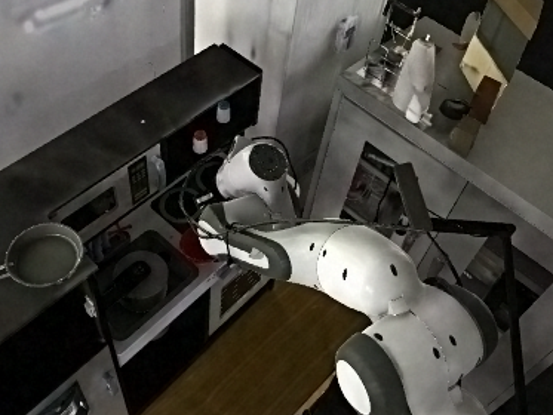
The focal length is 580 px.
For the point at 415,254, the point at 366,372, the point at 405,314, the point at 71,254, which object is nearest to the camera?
the point at 366,372

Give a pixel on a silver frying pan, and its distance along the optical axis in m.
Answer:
[28, 252], 1.014 m

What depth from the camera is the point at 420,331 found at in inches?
27.74

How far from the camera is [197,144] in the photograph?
136.6cm

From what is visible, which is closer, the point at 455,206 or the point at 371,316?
the point at 371,316

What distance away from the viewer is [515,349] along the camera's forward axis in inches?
48.20

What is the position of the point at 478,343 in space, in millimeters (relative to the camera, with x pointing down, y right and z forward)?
(165, 247, 725)

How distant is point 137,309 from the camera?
141.5cm

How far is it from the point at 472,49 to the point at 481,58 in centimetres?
5.4

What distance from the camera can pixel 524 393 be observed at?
117.2 centimetres

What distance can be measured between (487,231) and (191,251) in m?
0.715

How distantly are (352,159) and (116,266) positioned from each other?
2.562 feet

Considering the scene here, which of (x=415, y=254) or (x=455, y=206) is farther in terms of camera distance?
(x=415, y=254)

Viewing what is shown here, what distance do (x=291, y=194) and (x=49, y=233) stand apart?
1.414 ft

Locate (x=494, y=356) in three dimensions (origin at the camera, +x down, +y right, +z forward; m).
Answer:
(0.463, 0.682, 1.854)

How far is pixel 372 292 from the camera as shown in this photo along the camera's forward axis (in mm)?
726

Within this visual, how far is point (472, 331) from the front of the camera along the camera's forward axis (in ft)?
2.372

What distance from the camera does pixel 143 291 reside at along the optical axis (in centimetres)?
137.4
